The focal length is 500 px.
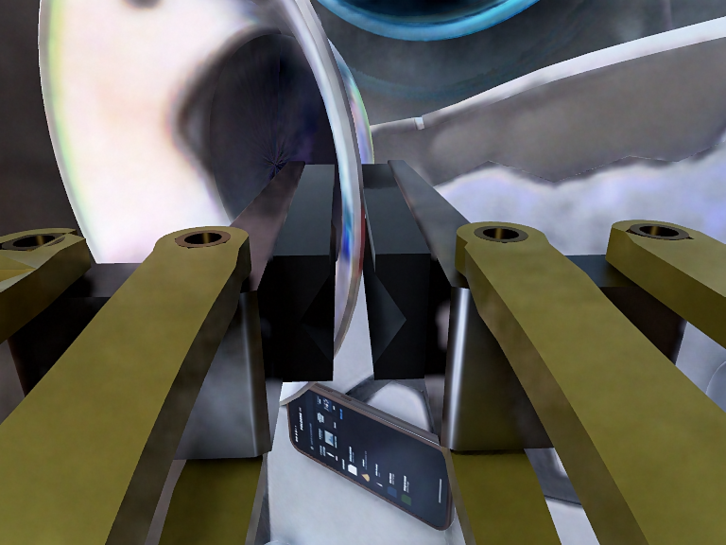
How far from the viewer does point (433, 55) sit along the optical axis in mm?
492

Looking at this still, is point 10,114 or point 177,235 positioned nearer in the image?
point 177,235

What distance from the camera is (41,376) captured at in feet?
0.18

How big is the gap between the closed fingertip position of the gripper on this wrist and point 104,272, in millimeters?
79

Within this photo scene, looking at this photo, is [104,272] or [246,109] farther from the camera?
[246,109]

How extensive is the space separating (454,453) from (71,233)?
2.09 inches

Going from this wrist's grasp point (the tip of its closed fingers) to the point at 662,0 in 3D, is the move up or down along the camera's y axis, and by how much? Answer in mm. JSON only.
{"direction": "up", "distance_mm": 184}

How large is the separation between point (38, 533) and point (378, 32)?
492mm

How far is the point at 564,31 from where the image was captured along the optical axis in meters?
0.42

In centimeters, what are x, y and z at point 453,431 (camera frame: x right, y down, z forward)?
(1.1, 2.0, 6.2)

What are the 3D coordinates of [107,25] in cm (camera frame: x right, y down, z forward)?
(-8.0, -7.8, 15.8)

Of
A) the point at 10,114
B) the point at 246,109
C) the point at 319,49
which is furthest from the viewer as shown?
the point at 10,114

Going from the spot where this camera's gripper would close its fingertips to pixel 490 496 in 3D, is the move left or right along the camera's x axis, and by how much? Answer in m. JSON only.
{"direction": "right", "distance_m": 0.018}

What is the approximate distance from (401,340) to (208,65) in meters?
0.15

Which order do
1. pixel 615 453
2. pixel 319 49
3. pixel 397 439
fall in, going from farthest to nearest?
pixel 397 439 → pixel 319 49 → pixel 615 453

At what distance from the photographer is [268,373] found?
2.42 inches

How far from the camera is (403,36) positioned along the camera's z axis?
44.2 cm

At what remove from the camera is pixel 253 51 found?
167 millimetres

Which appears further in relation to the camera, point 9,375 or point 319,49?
point 9,375

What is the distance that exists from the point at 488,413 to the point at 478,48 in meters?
0.47

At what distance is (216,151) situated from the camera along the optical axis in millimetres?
199

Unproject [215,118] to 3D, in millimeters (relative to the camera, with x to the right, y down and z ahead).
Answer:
(-57, -59, 193)

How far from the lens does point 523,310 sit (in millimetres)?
39

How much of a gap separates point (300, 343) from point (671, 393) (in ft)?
0.17

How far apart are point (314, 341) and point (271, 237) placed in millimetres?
16

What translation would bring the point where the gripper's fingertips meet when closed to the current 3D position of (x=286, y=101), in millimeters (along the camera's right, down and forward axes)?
(-21, -38, 33)

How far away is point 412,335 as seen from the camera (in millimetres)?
72
